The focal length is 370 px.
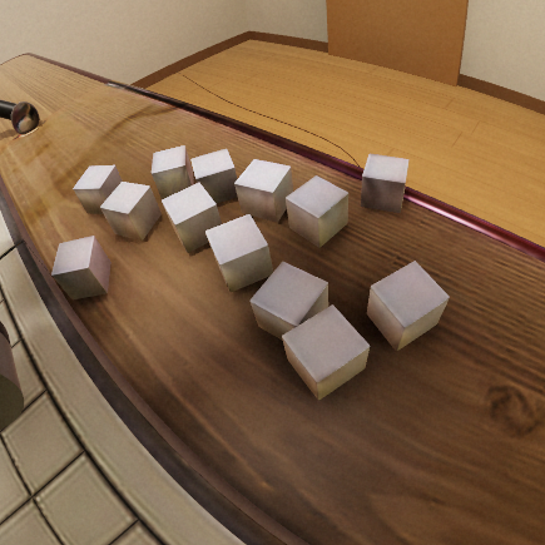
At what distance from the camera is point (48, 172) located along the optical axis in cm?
12.7

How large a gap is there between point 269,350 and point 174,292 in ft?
0.090

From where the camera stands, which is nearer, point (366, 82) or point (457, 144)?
point (457, 144)

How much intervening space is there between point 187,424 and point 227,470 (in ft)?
0.039

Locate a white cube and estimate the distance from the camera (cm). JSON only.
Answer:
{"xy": [414, 303], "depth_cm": 6.3}

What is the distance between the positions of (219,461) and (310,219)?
0.055m

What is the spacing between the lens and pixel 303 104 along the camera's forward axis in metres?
1.586

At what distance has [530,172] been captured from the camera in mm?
1124

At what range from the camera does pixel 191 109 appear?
0.461ft

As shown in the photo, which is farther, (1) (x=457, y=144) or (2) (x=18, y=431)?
(1) (x=457, y=144)

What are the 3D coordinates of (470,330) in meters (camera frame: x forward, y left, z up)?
(0.069, -0.041, -0.014)

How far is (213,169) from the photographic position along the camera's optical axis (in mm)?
95

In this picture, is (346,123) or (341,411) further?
(346,123)

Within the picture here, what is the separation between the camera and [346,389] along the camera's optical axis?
6.7 cm

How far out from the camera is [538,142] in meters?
1.227

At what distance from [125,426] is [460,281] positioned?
0.239 ft

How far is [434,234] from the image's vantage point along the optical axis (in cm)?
8.5

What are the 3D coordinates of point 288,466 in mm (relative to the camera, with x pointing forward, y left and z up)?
(59, -2, -35)
